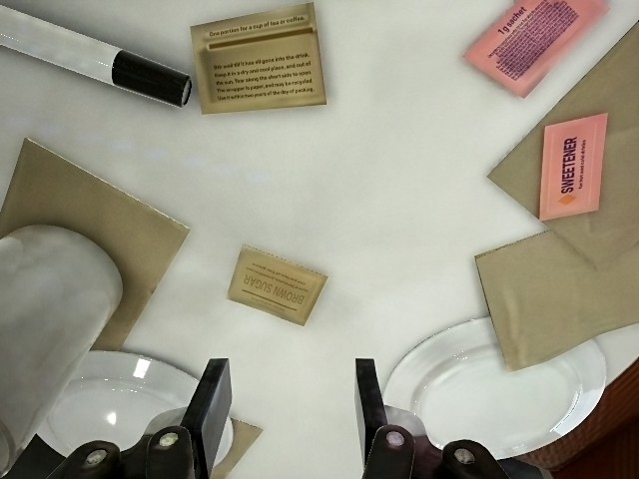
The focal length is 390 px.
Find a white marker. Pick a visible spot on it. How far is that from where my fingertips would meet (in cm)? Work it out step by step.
Where the fingertips would meet: at (292, 372), depth ~ 16.5 cm
White marker: at (33, 40), depth ~ 19.2 cm
Forward = object depth - fingertip depth = 19.2 - 16.5 = 2.7 cm
Right of the fingertips ~ -12.8 cm
Down from the fingertips ~ -15.3 cm
Total distance = sqrt(forward**2 + right**2 + down**2) = sqrt(2.7**2 + (-12.8)**2 + (-15.3)**2) = 20.1 cm
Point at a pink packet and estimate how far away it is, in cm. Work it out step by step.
Location: (578, 194)
Edge pixels: (569, 215), (576, 119)
Apparent span = sqrt((576 - 569)**2 + (215 - 119)**2) = 96 px
Physical span ~ 6.0 cm
Distance from the camera = focal length * physical span / apparent span = 390 * 6.0 / 96 = 24.4 cm
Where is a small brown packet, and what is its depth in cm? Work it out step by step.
Location: (259, 78)
Edge pixels: (195, 69), (320, 53)
Apparent span = sqrt((320 - 195)**2 + (69 - 53)**2) = 126 px
Physical span ~ 6.8 cm
Distance from the camera = focal length * physical span / apparent span = 390 * 6.8 / 126 = 21.0 cm
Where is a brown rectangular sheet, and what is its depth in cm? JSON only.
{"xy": [619, 182], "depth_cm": 24.3}
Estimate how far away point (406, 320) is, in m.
0.304
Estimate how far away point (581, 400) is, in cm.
34.0
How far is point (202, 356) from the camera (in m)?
0.325
